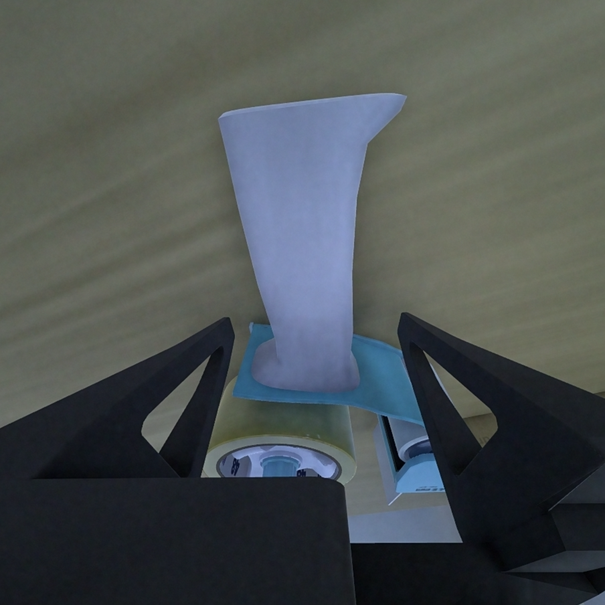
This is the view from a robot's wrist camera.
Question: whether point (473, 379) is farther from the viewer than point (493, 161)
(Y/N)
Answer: N.

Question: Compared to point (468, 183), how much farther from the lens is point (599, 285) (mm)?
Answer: 29 mm.

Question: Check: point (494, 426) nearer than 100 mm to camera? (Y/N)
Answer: N.

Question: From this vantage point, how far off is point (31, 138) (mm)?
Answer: 91 mm.

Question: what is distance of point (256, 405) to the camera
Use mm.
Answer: 137 mm.

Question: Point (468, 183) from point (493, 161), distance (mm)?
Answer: 12 mm.

